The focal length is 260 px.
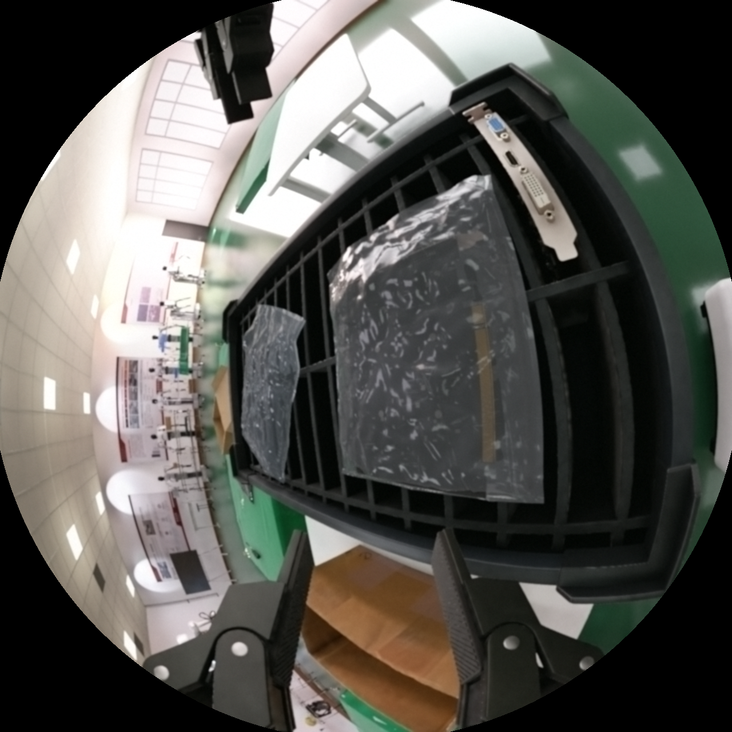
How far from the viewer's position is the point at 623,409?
0.083m

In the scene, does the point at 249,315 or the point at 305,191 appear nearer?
the point at 249,315

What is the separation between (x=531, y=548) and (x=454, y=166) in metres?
0.286

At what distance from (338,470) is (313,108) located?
3.800 feet

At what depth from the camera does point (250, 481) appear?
369 millimetres

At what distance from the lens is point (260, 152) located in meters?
1.157

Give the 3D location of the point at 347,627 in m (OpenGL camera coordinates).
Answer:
(-0.021, -0.305, -0.191)

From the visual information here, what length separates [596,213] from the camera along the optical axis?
0.100 m

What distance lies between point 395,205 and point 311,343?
0.172 metres

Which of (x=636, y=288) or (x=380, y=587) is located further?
(x=380, y=587)

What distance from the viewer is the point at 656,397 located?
7.6cm

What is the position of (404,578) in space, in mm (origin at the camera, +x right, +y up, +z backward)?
(55, -310, -286)

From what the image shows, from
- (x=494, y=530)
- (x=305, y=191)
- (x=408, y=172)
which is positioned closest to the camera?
(x=494, y=530)

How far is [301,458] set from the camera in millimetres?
291

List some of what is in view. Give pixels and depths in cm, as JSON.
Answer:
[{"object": "plastic package", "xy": [274, 424], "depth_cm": 29.1}]

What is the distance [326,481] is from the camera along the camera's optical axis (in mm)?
262

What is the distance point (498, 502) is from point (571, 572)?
0.219 feet

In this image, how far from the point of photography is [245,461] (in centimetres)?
42.2
